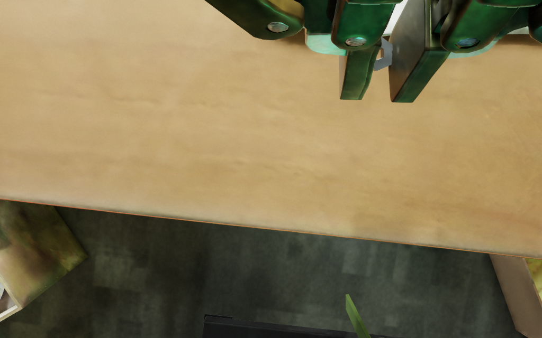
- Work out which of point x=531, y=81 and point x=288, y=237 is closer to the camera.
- point x=531, y=81
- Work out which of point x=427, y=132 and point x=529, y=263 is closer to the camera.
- point x=427, y=132
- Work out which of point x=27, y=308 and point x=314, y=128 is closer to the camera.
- point x=314, y=128
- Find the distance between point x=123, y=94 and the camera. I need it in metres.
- about 0.225 m
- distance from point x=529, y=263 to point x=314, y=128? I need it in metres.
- about 0.970 m
